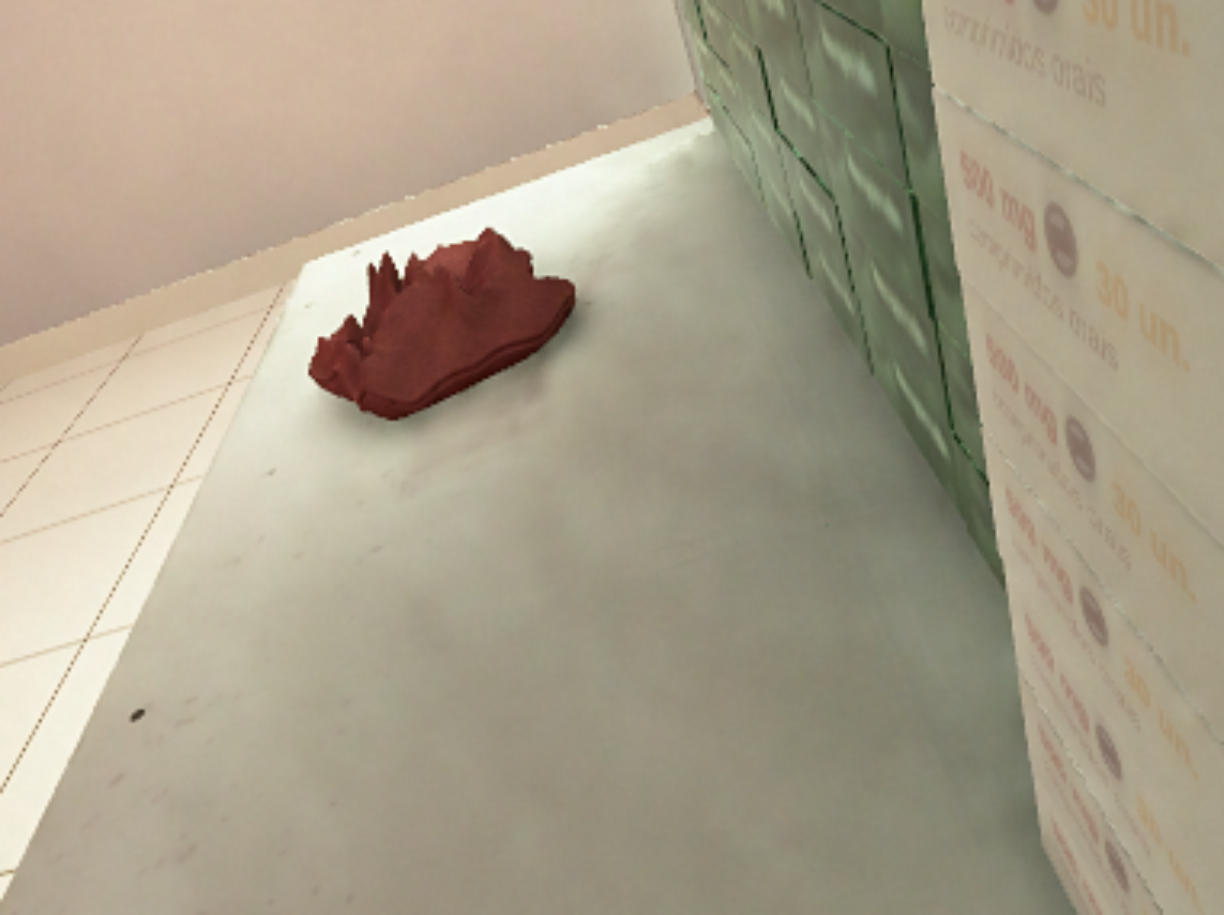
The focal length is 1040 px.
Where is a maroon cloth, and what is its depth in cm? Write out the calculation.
Pixel: (406, 322)
Opposite edges: (311, 377), (533, 267)
Size in pixels = sqrt((533 - 311)**2 + (377 - 267)**2) = 248 px
Actual size ~ 10.7 cm
Depth = focal length * actual size / size in pixels = 1040 * 10.7 / 248 = 44.9 cm
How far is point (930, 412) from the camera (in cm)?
25.2
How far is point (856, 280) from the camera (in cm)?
29.4
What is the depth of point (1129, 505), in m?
0.09
